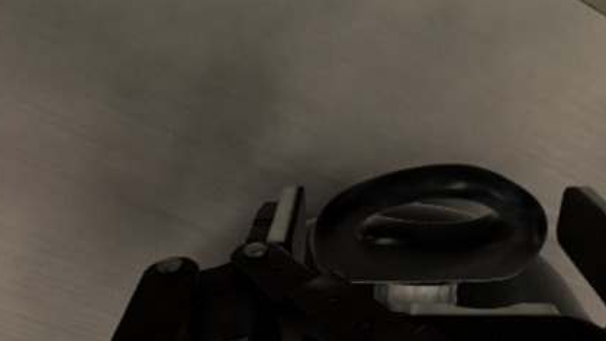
Q1. To get the tool pointing straight at the spot at pixel [83, 79], which way do I go and by how much (centimeters)?
A1. 16.4 cm to the left and 2.2 cm up

